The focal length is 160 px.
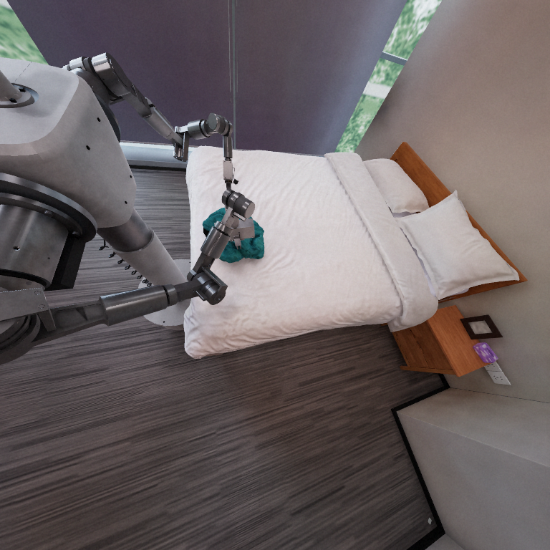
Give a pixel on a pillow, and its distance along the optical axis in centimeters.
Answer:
(447, 246), 115.9 centimeters

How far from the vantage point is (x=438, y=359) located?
4.143 ft

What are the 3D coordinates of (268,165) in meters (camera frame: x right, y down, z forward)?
(-0.058, -0.934, 1.397)

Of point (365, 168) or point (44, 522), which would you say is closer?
point (44, 522)

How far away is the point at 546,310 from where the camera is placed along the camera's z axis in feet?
3.38

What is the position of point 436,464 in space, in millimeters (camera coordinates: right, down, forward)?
(1093, 1282, 1112)

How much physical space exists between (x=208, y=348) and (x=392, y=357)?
171.8cm

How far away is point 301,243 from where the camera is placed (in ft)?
3.69

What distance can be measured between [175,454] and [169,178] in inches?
100.90

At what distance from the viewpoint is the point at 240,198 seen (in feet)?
1.78

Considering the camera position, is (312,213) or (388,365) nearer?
(312,213)

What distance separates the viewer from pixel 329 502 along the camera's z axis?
3.552 ft

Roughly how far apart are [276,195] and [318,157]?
0.73 m

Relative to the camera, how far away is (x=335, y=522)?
3.442 feet

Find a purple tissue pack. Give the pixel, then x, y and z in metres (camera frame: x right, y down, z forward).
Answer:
(485, 356), at (1.552, 0.600, 1.214)

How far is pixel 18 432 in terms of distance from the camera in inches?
37.13

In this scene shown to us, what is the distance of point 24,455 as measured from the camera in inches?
35.96

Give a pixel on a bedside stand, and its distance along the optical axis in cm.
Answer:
[451, 354], 120.7 cm

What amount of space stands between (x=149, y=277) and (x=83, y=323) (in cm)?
53.1

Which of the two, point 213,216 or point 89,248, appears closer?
point 213,216
